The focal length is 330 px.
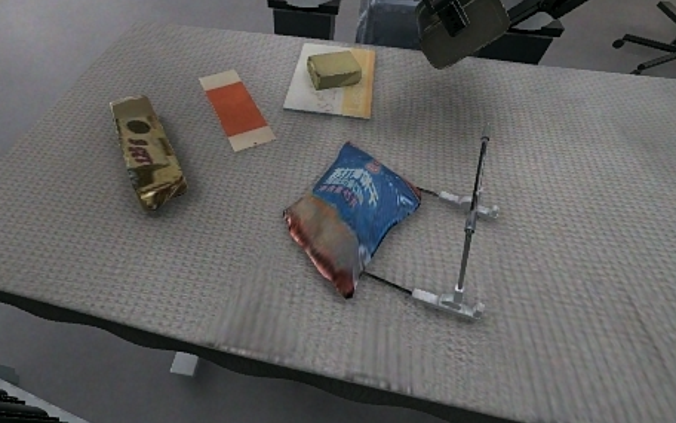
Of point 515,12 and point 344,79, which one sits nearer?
point 515,12

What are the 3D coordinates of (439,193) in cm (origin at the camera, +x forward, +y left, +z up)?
(46.6, -13.6, 2.8)

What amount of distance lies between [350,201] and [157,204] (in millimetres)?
239

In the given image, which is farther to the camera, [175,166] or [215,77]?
[215,77]

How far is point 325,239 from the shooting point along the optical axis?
39.8 cm

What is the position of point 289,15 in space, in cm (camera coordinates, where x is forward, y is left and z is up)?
(75.0, 11.9, 47.2)

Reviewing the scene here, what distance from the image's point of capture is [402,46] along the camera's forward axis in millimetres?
832

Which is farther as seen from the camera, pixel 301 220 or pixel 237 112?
pixel 237 112

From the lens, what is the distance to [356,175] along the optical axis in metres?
0.44

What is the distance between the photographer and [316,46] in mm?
648

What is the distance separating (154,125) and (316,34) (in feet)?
1.67

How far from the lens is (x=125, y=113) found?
0.45 metres

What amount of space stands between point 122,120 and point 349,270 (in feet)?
1.25

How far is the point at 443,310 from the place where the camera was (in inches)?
14.97

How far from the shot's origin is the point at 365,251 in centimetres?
40.1

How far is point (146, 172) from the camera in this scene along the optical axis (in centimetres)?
39.3

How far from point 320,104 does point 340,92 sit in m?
0.05
